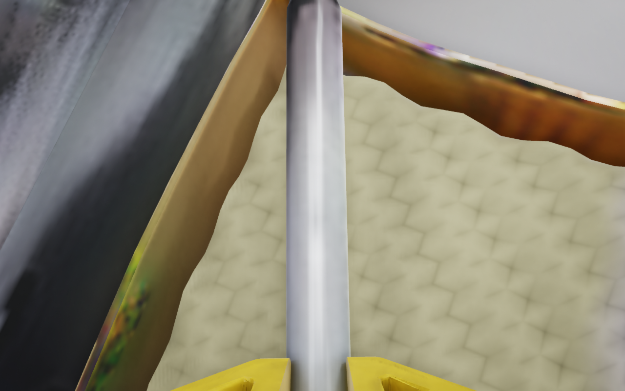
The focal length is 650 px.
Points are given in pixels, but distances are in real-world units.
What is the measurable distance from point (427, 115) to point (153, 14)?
0.10 metres

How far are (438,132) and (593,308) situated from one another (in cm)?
5.0

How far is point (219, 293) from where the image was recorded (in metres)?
0.14

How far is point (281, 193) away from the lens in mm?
143

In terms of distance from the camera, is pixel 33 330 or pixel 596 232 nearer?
pixel 596 232

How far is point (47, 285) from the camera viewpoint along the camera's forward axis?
0.17m

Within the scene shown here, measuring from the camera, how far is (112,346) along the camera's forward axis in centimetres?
13.0

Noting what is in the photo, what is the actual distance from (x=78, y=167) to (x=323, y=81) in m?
0.10

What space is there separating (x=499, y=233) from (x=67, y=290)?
110 mm

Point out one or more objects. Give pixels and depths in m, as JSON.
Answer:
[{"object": "slender silver cylinder", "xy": [310, 132], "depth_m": 0.102}]

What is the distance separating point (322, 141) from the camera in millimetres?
101

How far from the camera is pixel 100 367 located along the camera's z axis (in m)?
0.13

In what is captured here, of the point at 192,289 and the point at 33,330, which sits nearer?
the point at 192,289

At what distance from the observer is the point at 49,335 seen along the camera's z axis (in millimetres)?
167

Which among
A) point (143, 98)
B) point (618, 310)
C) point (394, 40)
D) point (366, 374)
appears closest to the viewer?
point (366, 374)

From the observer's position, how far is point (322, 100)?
0.10 m

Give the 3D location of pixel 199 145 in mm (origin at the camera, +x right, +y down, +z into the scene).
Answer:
(-25, -11, 145)

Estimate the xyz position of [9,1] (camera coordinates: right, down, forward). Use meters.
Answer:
(-0.097, -0.062, 0.207)
